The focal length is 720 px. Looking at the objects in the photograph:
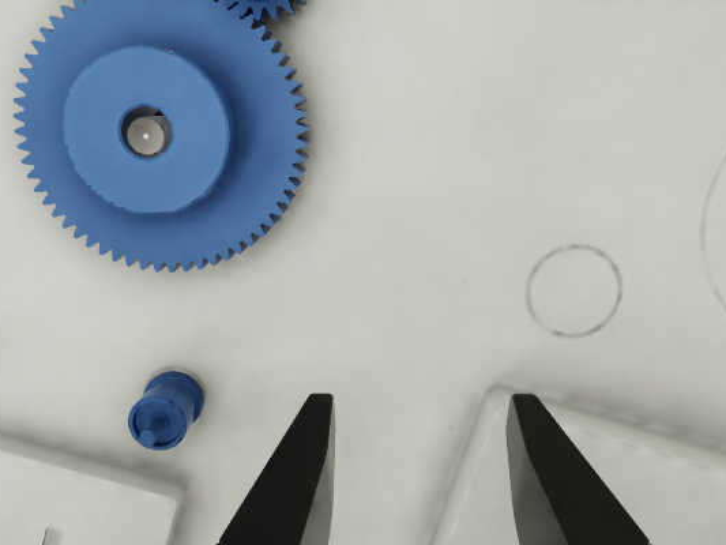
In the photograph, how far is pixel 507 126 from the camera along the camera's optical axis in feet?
0.532

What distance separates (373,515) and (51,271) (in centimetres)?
10.0

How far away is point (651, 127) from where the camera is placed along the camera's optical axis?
0.161 m

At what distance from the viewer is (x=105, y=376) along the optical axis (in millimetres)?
178

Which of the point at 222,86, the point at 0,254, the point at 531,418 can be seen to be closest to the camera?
the point at 531,418

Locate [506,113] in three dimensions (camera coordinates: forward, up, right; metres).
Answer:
(0.161, 0.036, 0.032)

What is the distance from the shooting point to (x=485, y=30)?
0.157 m

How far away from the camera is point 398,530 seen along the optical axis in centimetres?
18.6

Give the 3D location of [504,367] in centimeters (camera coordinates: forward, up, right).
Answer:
(17.5, -2.3, 3.5)

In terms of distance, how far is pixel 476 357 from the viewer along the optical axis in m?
0.175

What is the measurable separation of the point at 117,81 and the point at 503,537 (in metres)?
0.132

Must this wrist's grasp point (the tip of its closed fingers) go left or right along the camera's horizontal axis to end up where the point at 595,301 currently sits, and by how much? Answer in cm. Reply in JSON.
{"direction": "right", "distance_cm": 4.5}

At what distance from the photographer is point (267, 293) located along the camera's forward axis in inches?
6.79

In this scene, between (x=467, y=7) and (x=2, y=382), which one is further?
(x=2, y=382)

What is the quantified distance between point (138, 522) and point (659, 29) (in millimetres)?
167

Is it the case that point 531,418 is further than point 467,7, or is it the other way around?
point 467,7

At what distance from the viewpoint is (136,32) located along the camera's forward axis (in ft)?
0.493

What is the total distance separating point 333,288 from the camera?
0.564ft

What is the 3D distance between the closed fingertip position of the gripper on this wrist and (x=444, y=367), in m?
0.049

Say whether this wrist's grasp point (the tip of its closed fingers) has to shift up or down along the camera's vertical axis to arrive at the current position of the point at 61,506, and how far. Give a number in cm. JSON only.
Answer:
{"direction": "down", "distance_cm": 3.2}

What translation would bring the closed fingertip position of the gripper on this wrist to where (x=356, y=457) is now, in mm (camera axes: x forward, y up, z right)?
(54, -22, -12)

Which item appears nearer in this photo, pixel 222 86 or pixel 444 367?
pixel 222 86

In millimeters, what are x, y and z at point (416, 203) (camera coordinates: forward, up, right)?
(167, 16, 12)

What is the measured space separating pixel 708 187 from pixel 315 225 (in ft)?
0.300

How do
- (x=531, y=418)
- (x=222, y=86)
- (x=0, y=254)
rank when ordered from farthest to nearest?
(x=0, y=254) > (x=222, y=86) > (x=531, y=418)

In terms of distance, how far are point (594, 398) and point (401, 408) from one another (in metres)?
0.048
